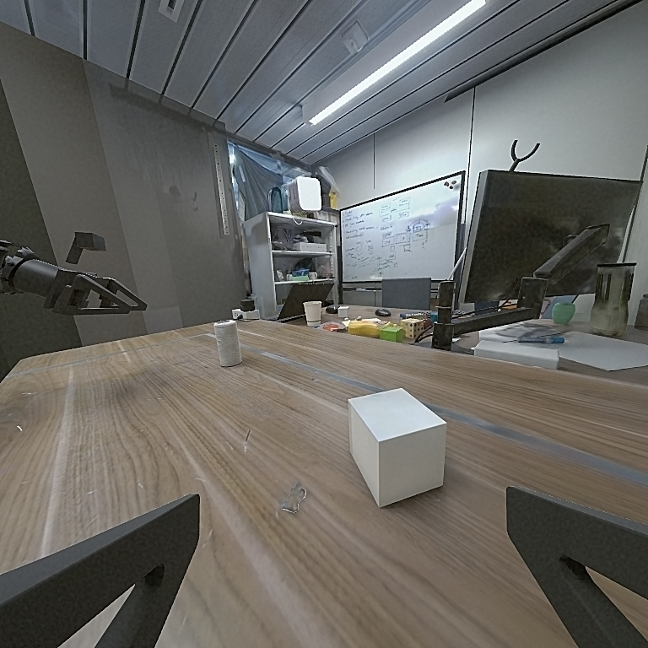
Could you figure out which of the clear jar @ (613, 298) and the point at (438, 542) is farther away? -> The clear jar @ (613, 298) is more distant.
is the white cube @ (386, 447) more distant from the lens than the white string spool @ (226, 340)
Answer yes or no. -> no
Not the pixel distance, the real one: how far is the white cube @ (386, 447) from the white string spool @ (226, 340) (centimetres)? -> That's roughly 42.6 centimetres.
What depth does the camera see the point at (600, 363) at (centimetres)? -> The depth is 50.9 centimetres.
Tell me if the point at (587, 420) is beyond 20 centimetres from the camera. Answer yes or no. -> yes
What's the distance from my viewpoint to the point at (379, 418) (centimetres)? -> I'd estimate 20.5 centimetres.
